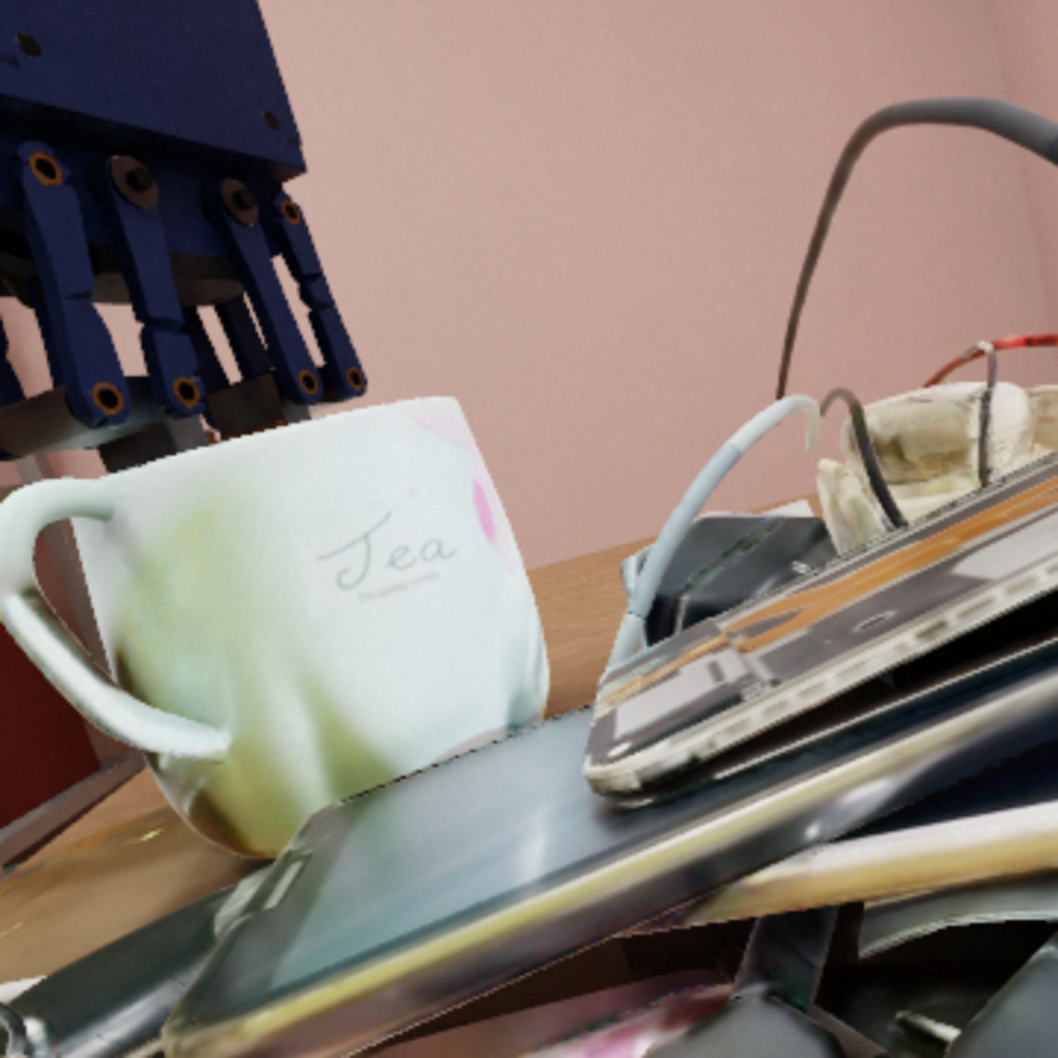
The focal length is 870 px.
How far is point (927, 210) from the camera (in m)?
1.23
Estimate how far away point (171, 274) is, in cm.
18.3
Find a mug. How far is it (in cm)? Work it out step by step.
Location: (386, 533)
Endpoints: (62, 693), (525, 577)
Size in the image = sqrt((525 - 62)^2 + (693 - 577)^2) = 477 px
Real size: about 9.1 cm
Depth = focal length * real size / size in the image = 870 * 9.1 / 477 = 16.6 cm
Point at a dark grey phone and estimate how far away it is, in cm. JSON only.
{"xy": [407, 856], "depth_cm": 11.3}
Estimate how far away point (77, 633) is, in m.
1.33
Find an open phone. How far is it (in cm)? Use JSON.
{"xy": [1024, 512], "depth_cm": 13.6}
